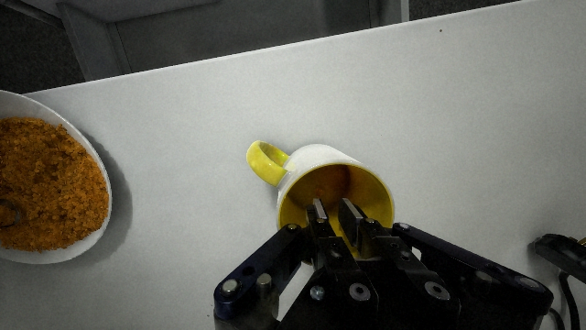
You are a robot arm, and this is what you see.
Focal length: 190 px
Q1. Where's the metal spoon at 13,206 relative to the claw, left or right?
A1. Left.

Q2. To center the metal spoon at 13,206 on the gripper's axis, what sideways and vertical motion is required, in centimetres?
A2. Left by 33.7 centimetres, down by 1.6 centimetres.

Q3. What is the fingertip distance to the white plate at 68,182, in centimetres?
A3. 27.4 centimetres.

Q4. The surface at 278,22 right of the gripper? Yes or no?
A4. No.

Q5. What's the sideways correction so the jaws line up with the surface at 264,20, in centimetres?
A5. Left by 8.2 centimetres.

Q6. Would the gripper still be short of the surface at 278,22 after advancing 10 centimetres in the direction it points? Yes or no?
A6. Yes.

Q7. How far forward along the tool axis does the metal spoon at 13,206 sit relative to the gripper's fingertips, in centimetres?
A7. 4.5 centimetres.

